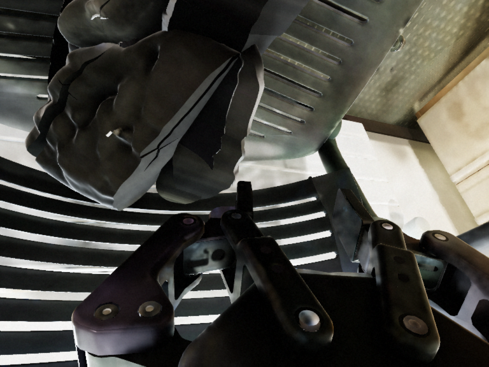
The depth at pixel (x=288, y=155) is 51.7 centimeters.
For the tool tip to get to pixel (x=146, y=103), move it 9.8 centimeters to the left, 3.9 centimeters up and 8.2 centimeters forward.
The gripper, to aim squarely at pixel (x=133, y=95), must move in the image up.
